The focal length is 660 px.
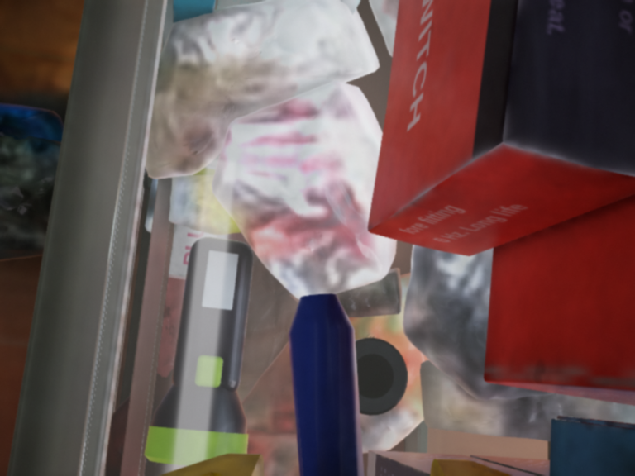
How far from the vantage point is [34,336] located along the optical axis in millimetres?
108

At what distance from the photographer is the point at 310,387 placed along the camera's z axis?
0.336 ft

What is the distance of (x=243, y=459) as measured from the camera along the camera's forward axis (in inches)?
3.36

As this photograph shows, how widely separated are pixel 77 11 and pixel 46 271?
963mm

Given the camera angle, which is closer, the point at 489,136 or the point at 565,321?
the point at 489,136

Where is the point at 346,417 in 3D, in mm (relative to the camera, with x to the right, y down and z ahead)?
(5, 28, 102)

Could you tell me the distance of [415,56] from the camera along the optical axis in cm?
11.1

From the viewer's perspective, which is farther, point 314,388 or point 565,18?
point 314,388

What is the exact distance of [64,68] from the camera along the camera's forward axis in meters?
0.940

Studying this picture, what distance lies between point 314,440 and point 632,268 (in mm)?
52

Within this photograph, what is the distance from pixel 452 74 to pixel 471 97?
0.010 metres

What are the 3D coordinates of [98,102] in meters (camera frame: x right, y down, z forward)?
(-0.039, -0.024, 0.117)

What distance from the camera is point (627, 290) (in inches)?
3.32

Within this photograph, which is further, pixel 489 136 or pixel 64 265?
pixel 64 265

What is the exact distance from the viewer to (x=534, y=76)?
74 mm

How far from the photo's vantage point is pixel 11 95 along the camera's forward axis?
3.005 ft
